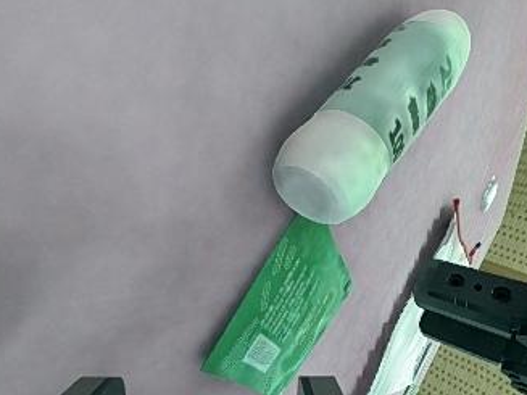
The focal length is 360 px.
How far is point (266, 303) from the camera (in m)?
0.160
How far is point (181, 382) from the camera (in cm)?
14.1
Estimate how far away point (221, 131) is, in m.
0.110
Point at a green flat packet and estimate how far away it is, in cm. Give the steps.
Pixel: (310, 281)
Opposite edges: (242, 385), (331, 237)
Size in the image = √((331 − 242)² + (385 − 237)²) = 173 px
Physical size ≈ 8.6 cm
Depth = focal length × physical size / size in the image = 360 × 8.6 / 173 = 17.9 cm
